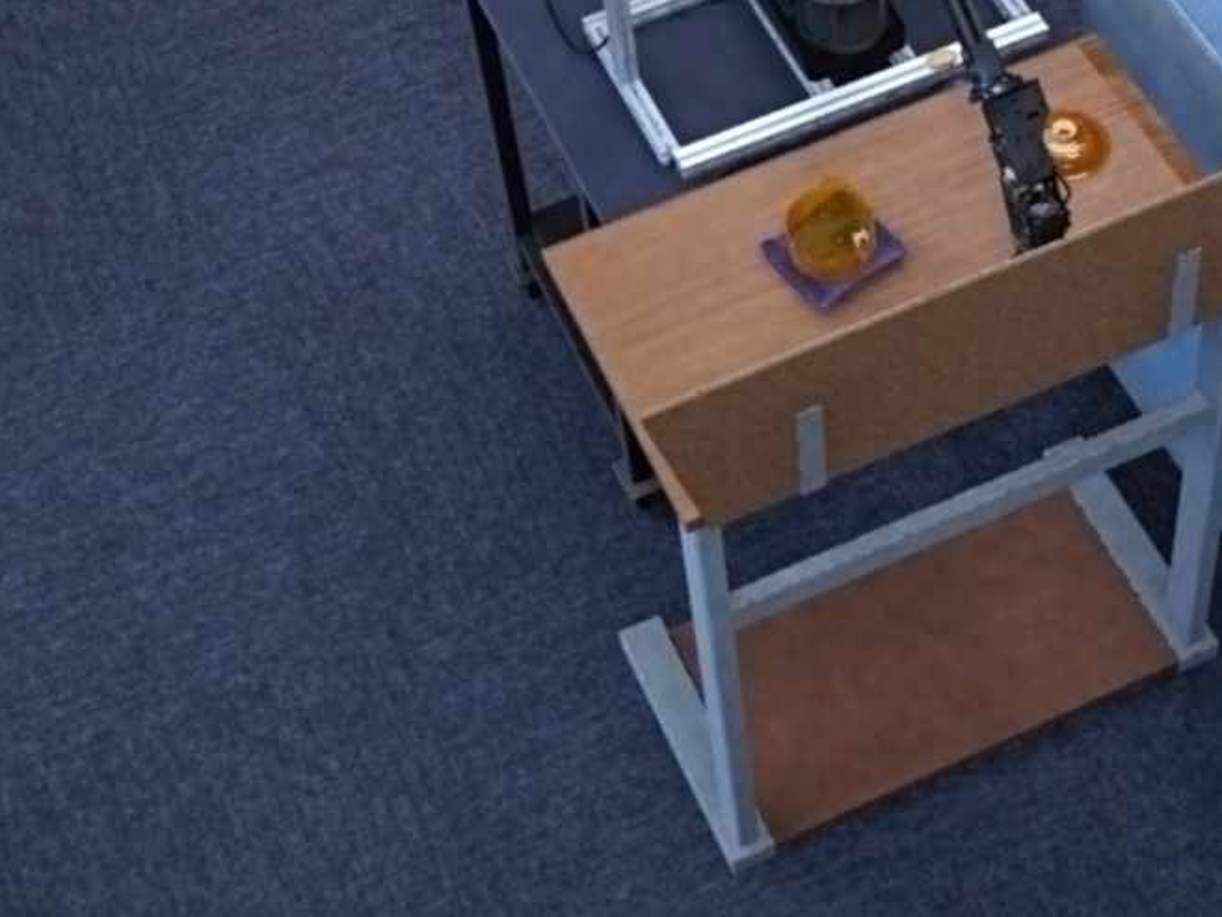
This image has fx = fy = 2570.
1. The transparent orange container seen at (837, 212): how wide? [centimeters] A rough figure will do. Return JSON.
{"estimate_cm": 9}
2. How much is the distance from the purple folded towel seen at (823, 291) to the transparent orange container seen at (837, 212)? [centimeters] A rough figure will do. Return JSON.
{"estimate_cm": 9}
